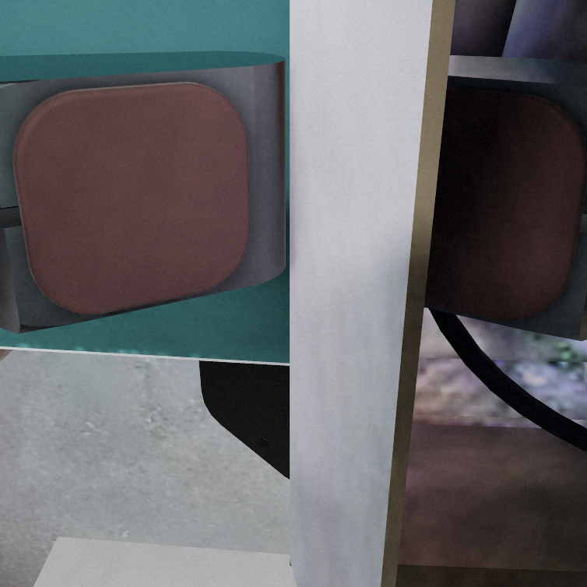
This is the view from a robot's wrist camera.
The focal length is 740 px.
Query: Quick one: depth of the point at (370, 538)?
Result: Around 84 mm.
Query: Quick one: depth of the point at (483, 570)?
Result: Around 154 mm.
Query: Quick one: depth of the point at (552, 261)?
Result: Around 94 mm.
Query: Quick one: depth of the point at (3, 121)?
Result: Around 89 mm.
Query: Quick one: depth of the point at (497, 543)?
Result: Around 160 mm.
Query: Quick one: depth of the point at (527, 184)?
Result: Around 92 mm.
